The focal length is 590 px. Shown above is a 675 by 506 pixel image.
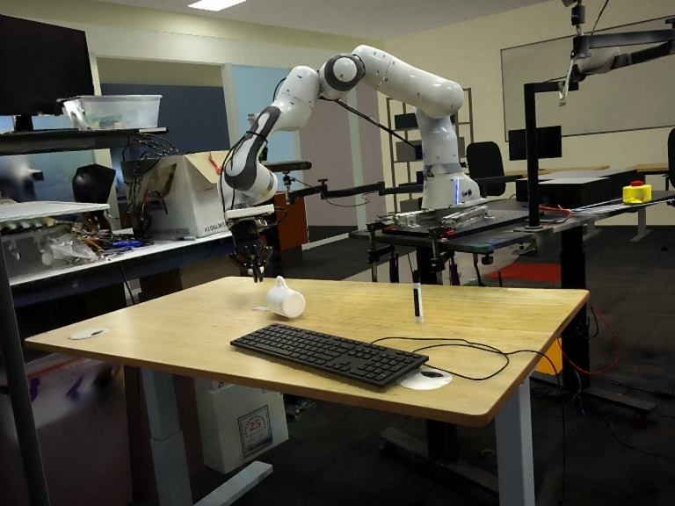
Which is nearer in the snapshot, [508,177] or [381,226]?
[381,226]

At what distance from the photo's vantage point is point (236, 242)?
65.84 inches

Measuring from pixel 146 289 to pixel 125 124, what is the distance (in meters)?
0.757

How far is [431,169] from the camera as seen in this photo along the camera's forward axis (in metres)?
1.857

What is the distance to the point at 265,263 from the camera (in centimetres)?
165.9

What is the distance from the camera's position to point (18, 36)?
2.397 metres

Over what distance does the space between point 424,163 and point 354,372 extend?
1.018 m

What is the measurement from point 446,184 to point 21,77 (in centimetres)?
178.5

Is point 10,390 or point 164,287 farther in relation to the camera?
point 164,287

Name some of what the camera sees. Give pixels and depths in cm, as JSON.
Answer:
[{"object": "keyboard cable", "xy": [561, 503], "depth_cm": 109.2}, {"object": "emergency stop button", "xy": [638, 192], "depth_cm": 206.3}, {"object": "black keyboard", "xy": [352, 363], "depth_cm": 106.4}, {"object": "white mug", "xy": [285, 302], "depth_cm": 145.0}]

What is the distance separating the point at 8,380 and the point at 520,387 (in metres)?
0.871

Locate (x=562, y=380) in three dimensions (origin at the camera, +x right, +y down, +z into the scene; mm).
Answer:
(952, 540, 2512)

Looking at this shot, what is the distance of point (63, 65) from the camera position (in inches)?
100.60

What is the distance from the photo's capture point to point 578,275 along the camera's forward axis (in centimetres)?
236.6

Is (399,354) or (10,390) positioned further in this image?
(399,354)

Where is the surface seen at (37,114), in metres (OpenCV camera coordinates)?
(-1.242, -0.573, 2.461)

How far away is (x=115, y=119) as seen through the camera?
2.555m

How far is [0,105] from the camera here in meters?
2.341
